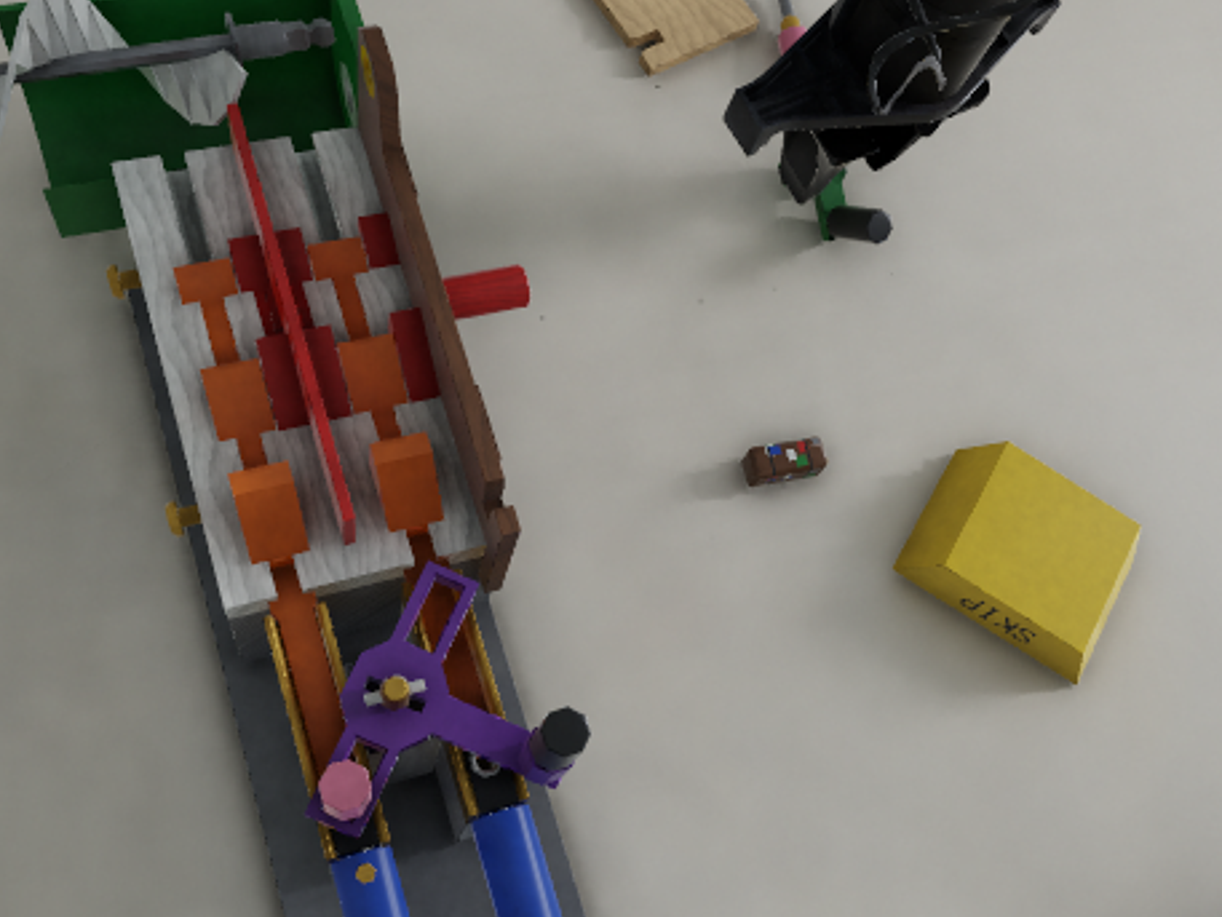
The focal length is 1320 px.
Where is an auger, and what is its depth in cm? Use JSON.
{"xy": [215, 73], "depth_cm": 48.3}
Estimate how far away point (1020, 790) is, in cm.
58.0
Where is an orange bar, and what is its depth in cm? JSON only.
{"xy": [397, 479], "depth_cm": 45.8}
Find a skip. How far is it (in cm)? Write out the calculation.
Location: (963, 552)
Opposite edges: (932, 494), (1112, 606)
Apparent size = sqrt((1112 - 932)^2 + (606 - 494)^2) = 212 px
True size ≈ 9.3 cm
Distance = focal length * true size / apparent size = 1320 * 9.3 / 212 = 57.9 cm
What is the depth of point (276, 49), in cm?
48.9
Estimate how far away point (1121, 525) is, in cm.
59.8
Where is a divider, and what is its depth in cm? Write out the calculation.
Location: (311, 370)
Opposite edges: (229, 104), (350, 545)
Apparent size = sqrt((350 - 229)^2 + (545 - 104)^2) = 457 px
True size ≈ 16.9 cm
Distance = focal length * true size / apparent size = 1320 * 16.9 / 457 = 48.8 cm
